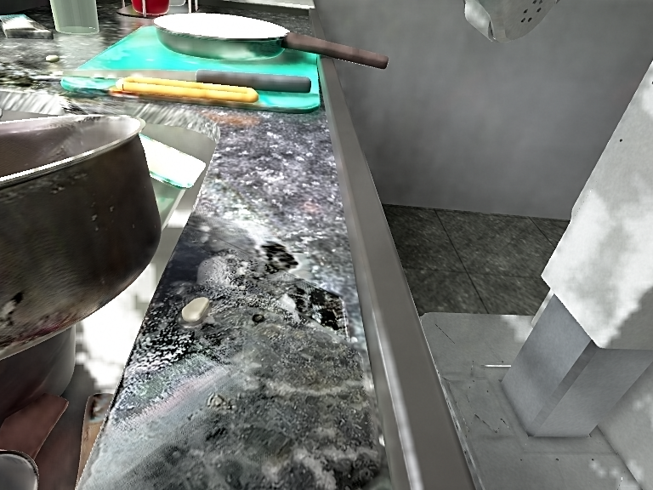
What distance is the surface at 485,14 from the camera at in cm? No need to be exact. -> 64 cm.
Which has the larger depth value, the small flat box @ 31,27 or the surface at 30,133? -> The small flat box @ 31,27.
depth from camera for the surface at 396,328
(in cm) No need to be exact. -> 18 cm.
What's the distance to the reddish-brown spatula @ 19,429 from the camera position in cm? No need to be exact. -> 24 cm.
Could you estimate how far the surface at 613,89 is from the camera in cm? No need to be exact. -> 176 cm.
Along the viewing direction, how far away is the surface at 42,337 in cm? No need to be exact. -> 16 cm.
